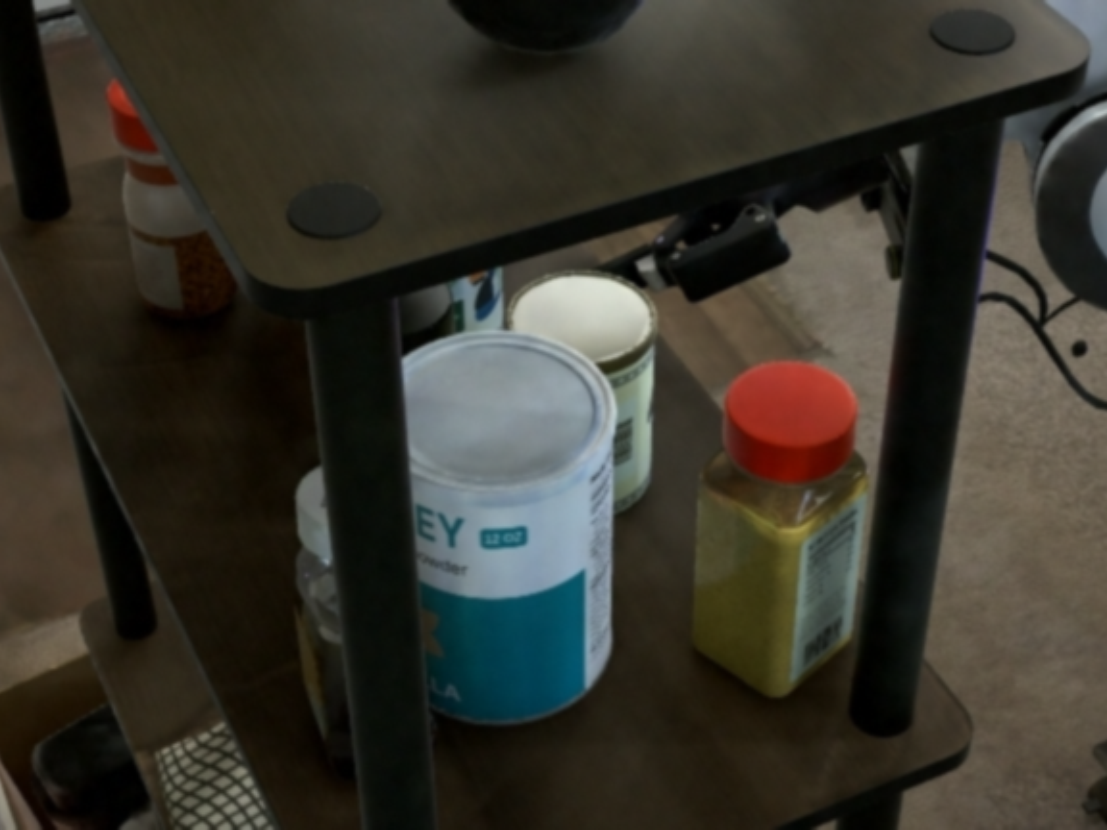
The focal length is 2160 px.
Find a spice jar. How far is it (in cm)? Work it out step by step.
Pixel: (756, 529)
Edge pixels: (695, 568), (858, 575)
Apparent size = sqrt((858 - 695)^2 + (575 - 568)^2) = 163 px
True size ≈ 7.3 cm
Depth = focal length * true size / apparent size = 2160 * 7.3 / 163 = 96.7 cm
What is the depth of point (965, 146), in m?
0.741
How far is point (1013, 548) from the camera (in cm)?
251.4
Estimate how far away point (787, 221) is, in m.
2.999
